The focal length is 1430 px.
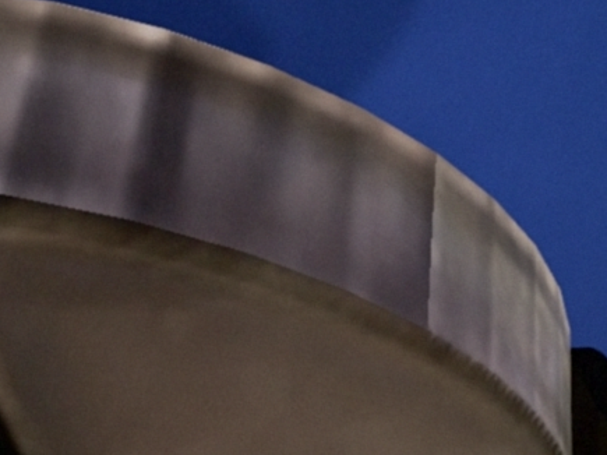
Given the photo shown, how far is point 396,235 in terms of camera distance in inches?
4.09

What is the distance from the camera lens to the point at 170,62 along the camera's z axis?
100 mm

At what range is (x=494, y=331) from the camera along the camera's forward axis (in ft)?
0.358

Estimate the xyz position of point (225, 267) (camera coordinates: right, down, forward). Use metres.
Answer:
(-0.005, 0.003, 0.094)

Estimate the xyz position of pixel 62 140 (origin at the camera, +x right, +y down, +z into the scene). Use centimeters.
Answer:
(-1.6, -0.6, 9.3)

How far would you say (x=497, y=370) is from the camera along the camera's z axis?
4.24 inches

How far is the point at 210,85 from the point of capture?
0.329 feet

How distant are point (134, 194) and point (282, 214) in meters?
0.011

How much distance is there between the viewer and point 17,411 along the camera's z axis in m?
0.111

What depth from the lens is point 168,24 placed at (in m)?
0.173

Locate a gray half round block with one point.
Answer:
[279,438]

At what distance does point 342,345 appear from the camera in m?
0.101
